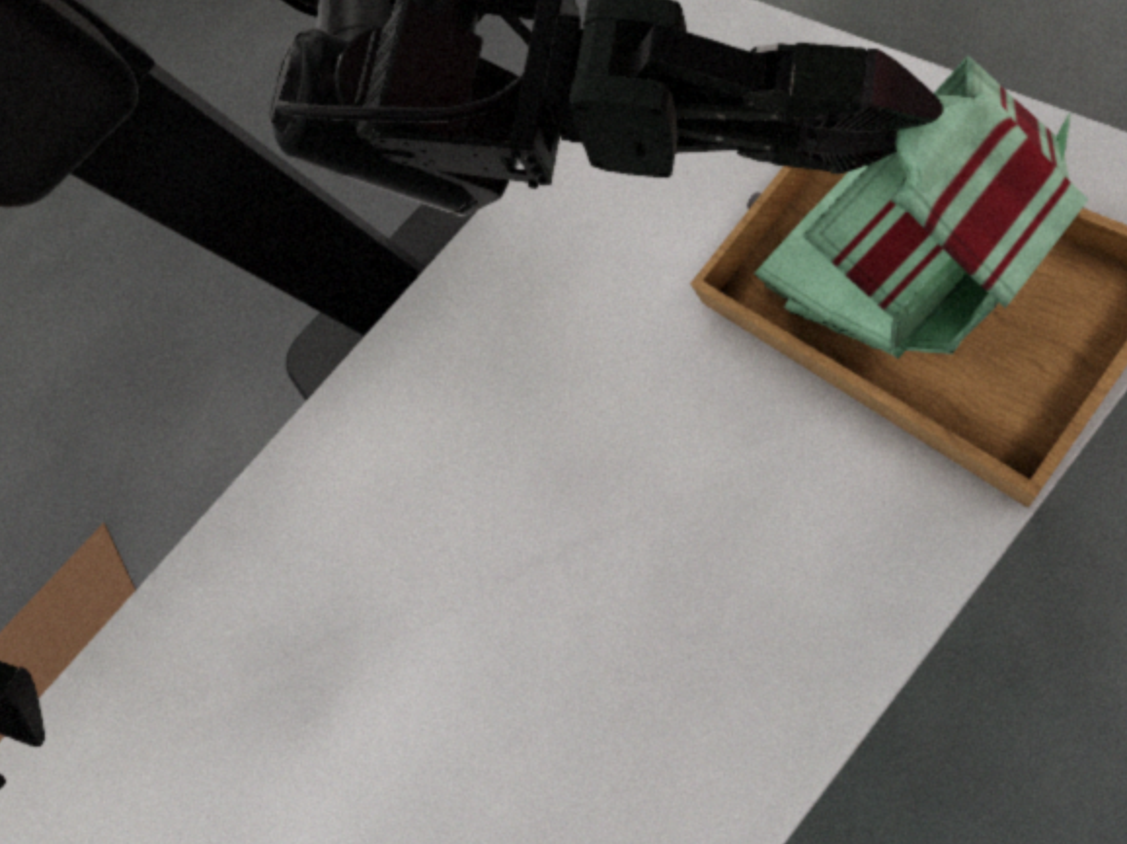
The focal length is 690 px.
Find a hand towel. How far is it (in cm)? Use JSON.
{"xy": [966, 223], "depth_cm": 34.1}
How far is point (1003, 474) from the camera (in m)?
0.446
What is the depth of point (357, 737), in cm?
56.7
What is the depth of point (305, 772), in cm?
57.1
